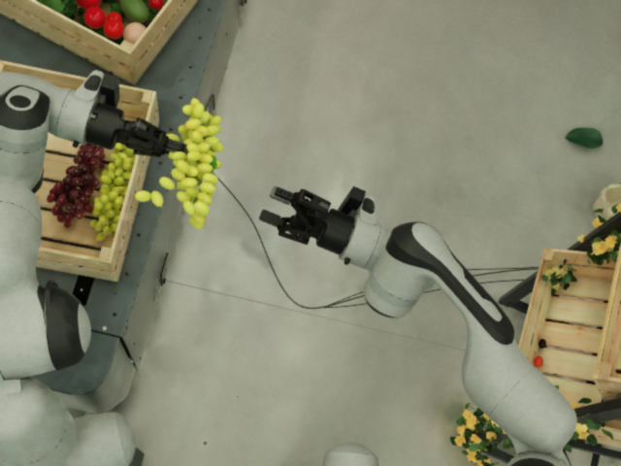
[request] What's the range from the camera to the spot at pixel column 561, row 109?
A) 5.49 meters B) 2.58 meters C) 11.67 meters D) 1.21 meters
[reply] B
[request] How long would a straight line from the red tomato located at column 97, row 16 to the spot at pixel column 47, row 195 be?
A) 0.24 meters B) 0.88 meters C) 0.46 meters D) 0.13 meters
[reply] C
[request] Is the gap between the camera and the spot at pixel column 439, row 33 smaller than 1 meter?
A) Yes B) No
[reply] B
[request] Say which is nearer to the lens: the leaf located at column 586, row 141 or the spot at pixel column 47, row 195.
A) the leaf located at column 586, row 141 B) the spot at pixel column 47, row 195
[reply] B
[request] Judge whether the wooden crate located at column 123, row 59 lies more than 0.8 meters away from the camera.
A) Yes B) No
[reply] A
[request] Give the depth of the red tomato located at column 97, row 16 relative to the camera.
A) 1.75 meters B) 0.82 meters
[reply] A
